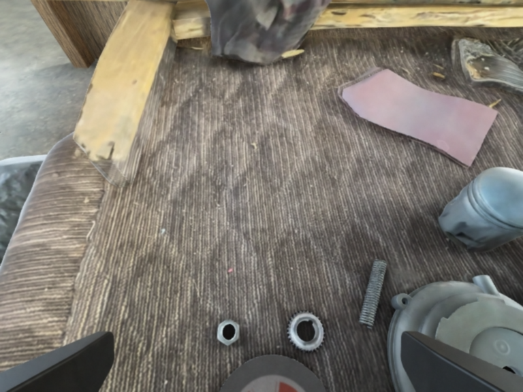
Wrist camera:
- For alignment with the grey steel nut, what lateral step should the arm take in m?
- left by 0.029 metres
- For alignment with the silver piston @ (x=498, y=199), what lateral step should the arm take in m?
- right by 0.206 metres
- For alignment with the pink sheet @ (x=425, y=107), what lateral step should the arm take in m?
- right by 0.228 metres
- For alignment with the short pale plank @ (x=135, y=62), what lateral step should the arm take in m?
- left by 0.158 metres
- For alignment with the steel coil spring, what lateral step should the arm take in m?
- right by 0.106 metres
- For alignment with the small silver gear ring, what lateral step should the arm take in m?
- right by 0.042 metres
- image from the wrist: is it up or down to get on the short pale plank @ (x=135, y=62)
- up
- Fingertips: closer than 0.083 metres to the point at (x=176, y=363)? (yes/no)
- no
